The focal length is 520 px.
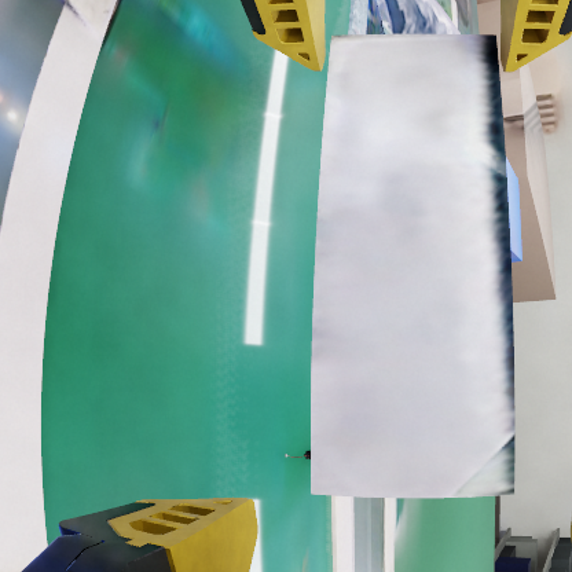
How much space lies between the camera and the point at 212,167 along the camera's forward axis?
17.13 inches

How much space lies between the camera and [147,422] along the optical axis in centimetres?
37.2

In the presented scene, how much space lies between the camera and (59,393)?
0.31 m

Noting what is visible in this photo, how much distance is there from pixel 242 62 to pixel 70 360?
0.31m

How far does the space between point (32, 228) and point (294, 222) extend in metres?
0.30

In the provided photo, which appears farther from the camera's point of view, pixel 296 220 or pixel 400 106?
pixel 296 220

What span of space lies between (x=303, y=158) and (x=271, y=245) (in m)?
0.12

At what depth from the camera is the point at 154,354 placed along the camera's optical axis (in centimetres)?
38.2

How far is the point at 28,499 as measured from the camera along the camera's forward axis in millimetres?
278

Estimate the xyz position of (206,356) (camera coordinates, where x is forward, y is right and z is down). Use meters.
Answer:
(0.428, -0.067, 0.060)

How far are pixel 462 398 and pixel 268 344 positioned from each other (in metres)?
0.32

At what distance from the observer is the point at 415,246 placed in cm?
19.8

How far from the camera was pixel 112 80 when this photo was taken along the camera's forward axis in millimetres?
341

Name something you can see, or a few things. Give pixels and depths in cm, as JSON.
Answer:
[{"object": "grey rectangular block", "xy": [392, 140], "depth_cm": 20.6}, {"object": "white conveyor rail", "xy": [77, 17], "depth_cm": 30.2}]

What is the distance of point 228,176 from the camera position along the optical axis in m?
0.45

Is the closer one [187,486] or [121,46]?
[121,46]

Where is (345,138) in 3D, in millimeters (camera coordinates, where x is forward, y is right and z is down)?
(211, 25, -63)

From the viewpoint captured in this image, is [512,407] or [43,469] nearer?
[512,407]
